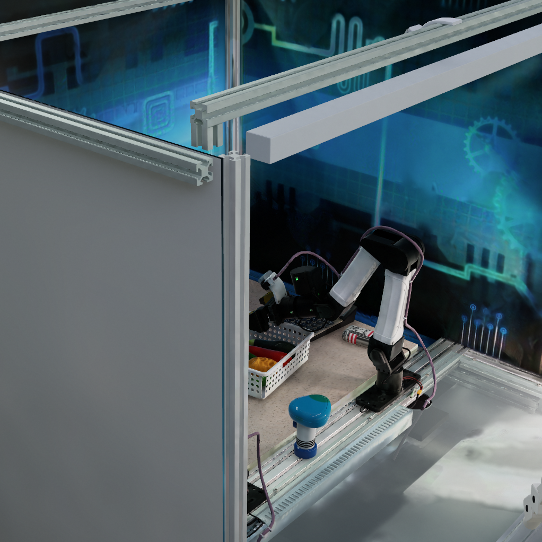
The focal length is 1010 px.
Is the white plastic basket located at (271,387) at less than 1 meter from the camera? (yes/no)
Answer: No
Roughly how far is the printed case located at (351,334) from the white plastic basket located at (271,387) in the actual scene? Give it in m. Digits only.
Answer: 0.34
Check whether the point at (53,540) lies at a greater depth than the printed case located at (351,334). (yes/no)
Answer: No
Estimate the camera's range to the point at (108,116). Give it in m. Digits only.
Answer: 2.57
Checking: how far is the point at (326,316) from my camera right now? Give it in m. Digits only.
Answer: 2.45
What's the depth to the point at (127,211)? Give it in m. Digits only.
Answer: 1.42
